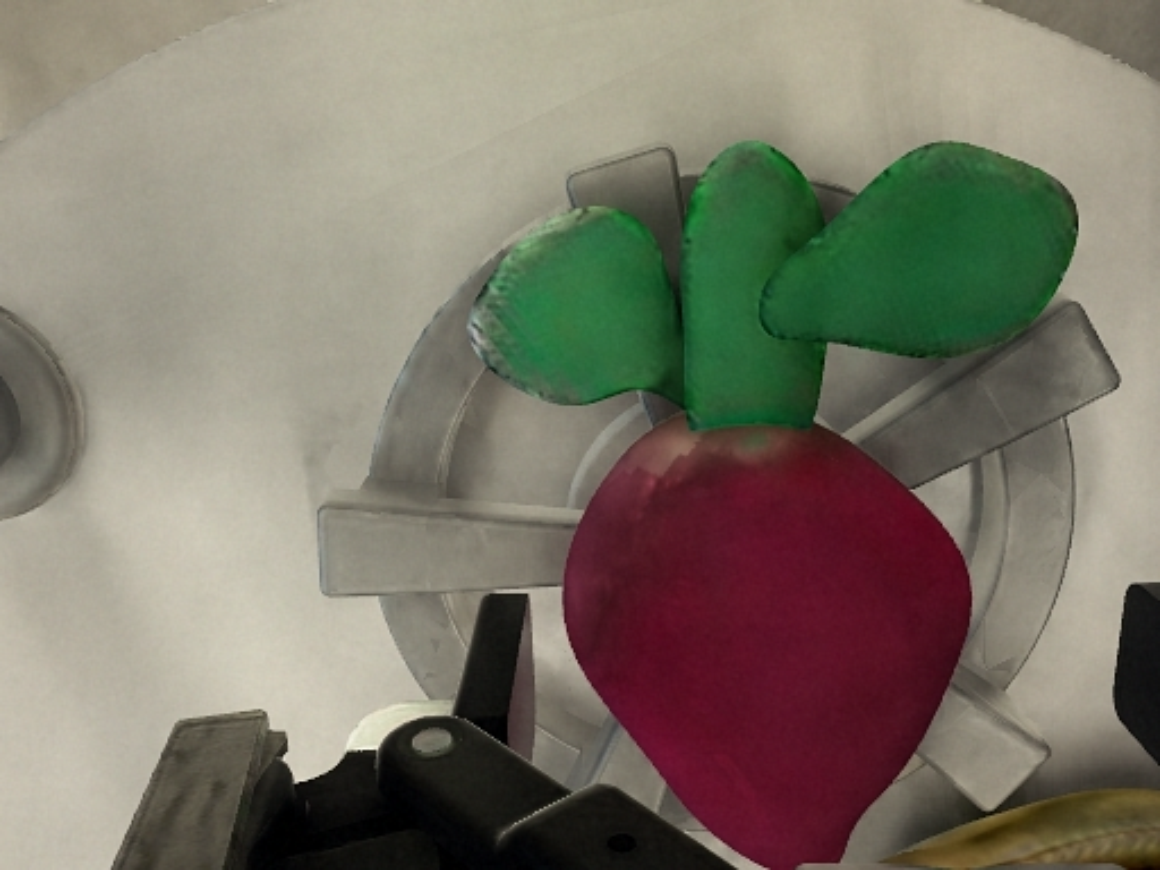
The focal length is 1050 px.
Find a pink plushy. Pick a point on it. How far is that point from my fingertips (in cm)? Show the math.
Where the fingertips would meet: pixel (801, 605), depth ≈ 16.9 cm
Pink plushy: pixel (814, 644), depth ≈ 14.2 cm
Forward = object depth − fingertip depth = 14.2 − 16.9 = -2.7 cm
Right of the fingertips ≈ -0.4 cm
Down from the fingertips ≈ 0.1 cm
Total distance = √(forward² + right² + down²) = √((-2.7)² + (-0.4)² + 0.1²) = 2.7 cm
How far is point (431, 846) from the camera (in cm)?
10.9
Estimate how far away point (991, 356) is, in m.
0.170
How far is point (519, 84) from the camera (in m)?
0.183
